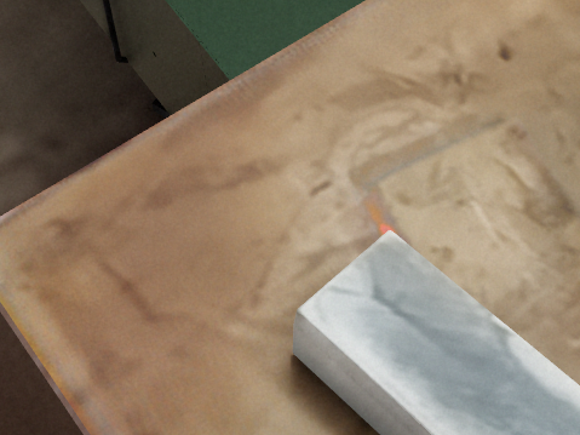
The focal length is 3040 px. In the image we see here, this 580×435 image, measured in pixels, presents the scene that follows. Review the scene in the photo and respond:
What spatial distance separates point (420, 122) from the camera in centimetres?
134.3

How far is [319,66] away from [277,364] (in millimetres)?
151

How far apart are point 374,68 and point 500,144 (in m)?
0.069

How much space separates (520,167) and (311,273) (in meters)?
0.104

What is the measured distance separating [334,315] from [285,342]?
3.9 centimetres

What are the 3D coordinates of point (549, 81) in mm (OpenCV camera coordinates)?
(115, -60, 1350)

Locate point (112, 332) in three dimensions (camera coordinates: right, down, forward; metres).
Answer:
(-0.076, 0.049, 1.300)

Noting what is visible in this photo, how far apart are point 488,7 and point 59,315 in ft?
0.791

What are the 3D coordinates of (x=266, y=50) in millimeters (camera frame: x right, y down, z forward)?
(-15, -112, 2038)

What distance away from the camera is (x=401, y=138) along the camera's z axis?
4.396 feet

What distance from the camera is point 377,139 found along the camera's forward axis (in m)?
1.340

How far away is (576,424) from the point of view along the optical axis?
122.8 centimetres

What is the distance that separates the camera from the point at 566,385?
1.237m

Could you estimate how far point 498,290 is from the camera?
4.259 feet

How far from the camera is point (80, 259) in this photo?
51.95 inches

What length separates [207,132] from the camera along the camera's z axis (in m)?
1.348

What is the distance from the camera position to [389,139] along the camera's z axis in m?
1.340
